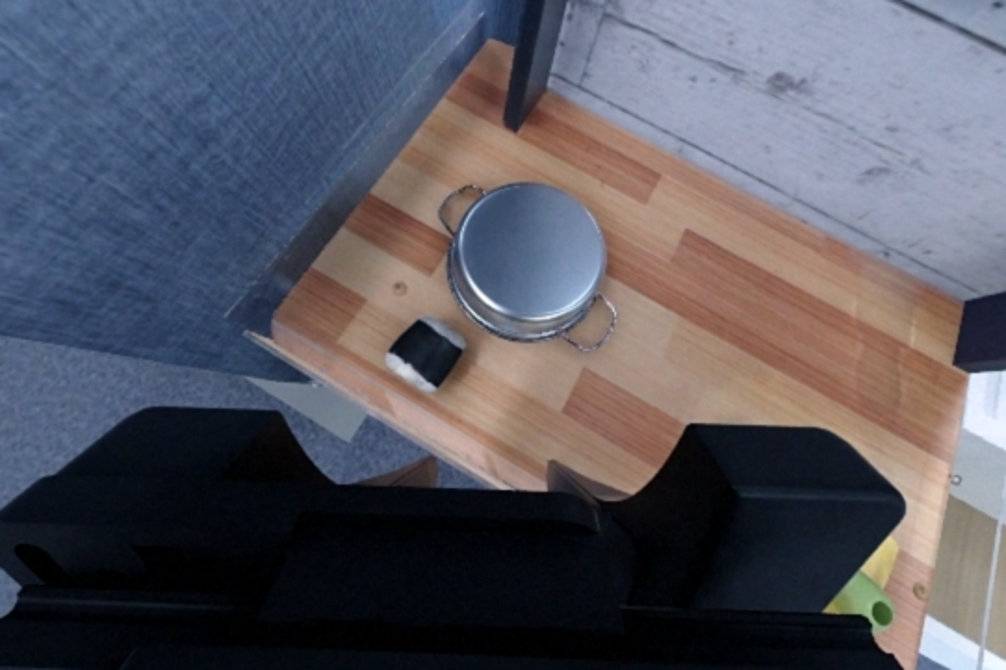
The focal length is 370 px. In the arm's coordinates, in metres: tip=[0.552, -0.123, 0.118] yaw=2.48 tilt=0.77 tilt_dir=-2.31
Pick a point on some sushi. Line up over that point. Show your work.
Sushi: pixel (437, 342)
Where the gripper would land: (486, 452)
Offset right in the picture ≈ -0.028 m
Offset up in the picture ≈ 0.054 m
Picture right, in the arm's axes = (cos(yaw), sin(yaw)) = (cos(2.48), sin(2.48)) = (-0.789, 0.614)
Picture up, in the arm's axes = (-sin(yaw), cos(yaw)) = (-0.614, -0.789)
Move = offset right × picture right + offset up × picture up = -0.028 × (-0.789, 0.614) + 0.054 × (-0.614, -0.789) = (-0.011, -0.060) m
New position = tip + move = (0.552, -0.123) + (-0.011, -0.060) = (0.541, -0.183) m
Distance to move = √((-0.011)² + (-0.060)²) = 0.061 m
Lined up already (within 0.02 m)? 0.061 ≥ 0.02, so no
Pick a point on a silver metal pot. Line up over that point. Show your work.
Silver metal pot: pixel (557, 260)
Where the gripper would land: (486, 452)
Offset right in the picture ≈ 0.034 m
Offset up in the picture ≈ 0.104 m
Picture right, in the arm's axes = (cos(yaw), sin(yaw)) = (cos(2.48), sin(2.48)) = (-0.789, 0.614)
Picture up, in the arm's axes = (-sin(yaw), cos(yaw)) = (-0.614, -0.789)
Move = offset right × picture right + offset up × picture up = 0.034 × (-0.789, 0.614) + 0.104 × (-0.614, -0.789) = (-0.091, -0.061) m
New position = tip + move = (0.552, -0.123) + (-0.091, -0.061) = (0.461, -0.184) m
Distance to move = √((-0.091)² + (-0.061)²) = 0.110 m
Lined up already (within 0.02 m)? 0.110 ≥ 0.02, so no
